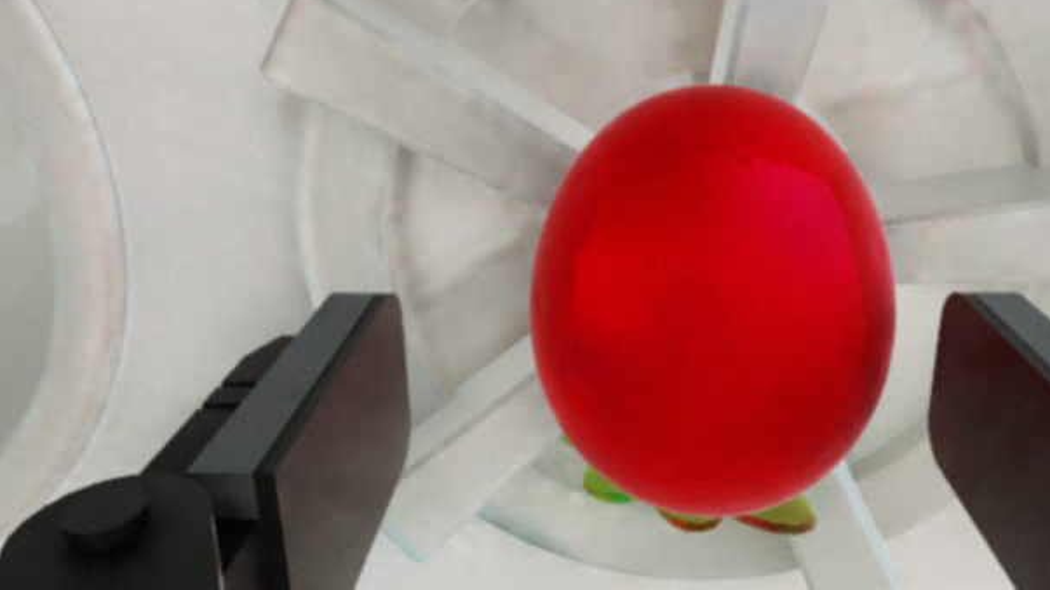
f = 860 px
**Question:** Does the red toy strawberry surpass 3 cm in width? Answer yes or no.
**Answer:** yes

**Question:** depth of the red toy strawberry
(in centimetres)
**Answer:** 9.1

